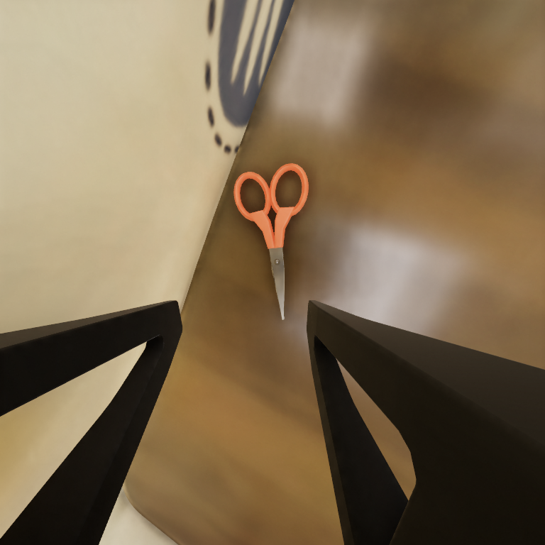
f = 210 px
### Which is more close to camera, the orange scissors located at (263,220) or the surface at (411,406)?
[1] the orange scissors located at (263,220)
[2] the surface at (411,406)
[2]

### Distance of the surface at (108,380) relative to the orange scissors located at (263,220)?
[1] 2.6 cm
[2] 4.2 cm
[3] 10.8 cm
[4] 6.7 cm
[3]

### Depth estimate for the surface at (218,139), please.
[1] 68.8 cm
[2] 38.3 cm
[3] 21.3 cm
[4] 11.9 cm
[4]

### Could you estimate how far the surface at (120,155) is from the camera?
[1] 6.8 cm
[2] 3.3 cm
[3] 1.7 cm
[1]

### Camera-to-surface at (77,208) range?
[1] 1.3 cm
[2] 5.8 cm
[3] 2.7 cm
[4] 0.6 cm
[2]

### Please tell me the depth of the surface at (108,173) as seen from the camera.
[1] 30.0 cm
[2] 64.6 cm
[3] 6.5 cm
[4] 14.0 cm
[3]

